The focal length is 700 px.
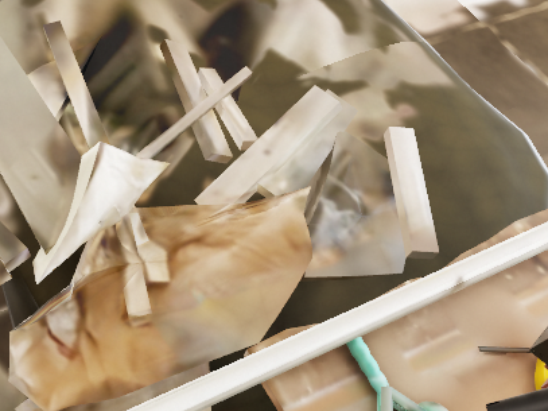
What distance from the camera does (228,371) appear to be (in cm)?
77.9

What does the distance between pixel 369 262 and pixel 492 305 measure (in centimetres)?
35.4

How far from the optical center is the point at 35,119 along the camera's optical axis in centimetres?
134.9

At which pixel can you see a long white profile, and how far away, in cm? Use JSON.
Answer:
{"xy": [492, 259], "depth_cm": 93.9}

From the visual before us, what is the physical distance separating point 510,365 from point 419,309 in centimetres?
12.4

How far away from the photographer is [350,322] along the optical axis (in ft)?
2.773

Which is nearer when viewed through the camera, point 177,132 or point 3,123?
point 3,123

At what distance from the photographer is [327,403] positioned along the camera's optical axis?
32.36 inches

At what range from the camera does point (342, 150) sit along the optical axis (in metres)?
1.458

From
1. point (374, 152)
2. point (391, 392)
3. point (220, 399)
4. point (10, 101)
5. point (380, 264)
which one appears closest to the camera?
point (220, 399)

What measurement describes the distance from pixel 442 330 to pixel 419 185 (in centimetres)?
38.2

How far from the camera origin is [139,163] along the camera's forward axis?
4.182 ft

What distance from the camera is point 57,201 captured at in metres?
1.221

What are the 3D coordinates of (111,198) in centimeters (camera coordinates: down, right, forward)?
(-1.2, -28.5, 120.9)

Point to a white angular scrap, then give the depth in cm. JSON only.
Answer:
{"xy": [121, 181], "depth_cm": 122.6}

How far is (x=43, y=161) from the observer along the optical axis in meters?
1.281

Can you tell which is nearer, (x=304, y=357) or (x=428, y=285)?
(x=304, y=357)

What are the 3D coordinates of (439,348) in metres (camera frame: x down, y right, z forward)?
(0.175, 0.201, 0.893)

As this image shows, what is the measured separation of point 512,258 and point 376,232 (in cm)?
38.8
